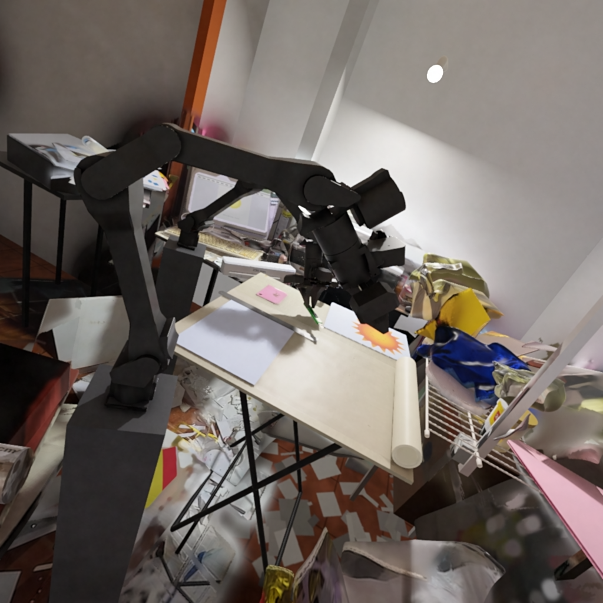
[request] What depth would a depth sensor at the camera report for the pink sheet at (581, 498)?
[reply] About 528 mm.
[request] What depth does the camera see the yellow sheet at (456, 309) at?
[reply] About 942 mm.
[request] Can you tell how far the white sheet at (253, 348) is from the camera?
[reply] About 817 mm.
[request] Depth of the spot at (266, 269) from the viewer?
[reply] About 1460 mm.
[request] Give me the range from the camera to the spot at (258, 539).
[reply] About 1209 mm.
